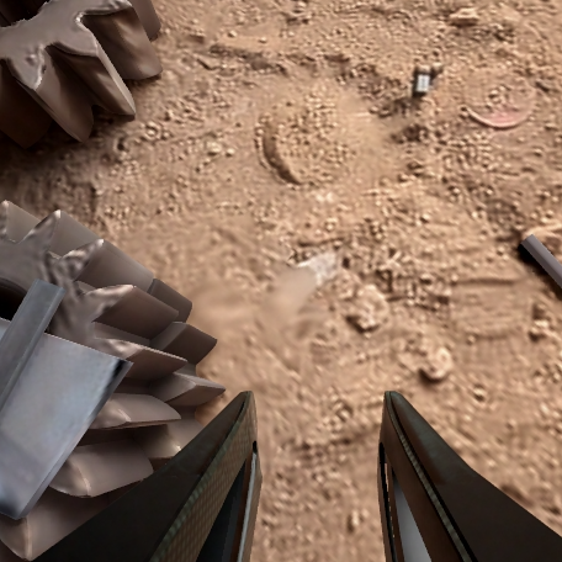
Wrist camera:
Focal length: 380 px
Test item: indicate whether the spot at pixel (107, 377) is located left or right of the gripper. left
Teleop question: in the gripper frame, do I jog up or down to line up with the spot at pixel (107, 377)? down
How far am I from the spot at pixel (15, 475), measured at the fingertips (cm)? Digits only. 13.0
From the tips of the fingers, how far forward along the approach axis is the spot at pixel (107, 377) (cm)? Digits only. 4.8
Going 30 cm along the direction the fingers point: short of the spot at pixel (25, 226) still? No
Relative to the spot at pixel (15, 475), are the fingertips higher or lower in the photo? Higher
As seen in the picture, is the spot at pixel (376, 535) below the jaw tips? Yes
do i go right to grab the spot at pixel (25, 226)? No
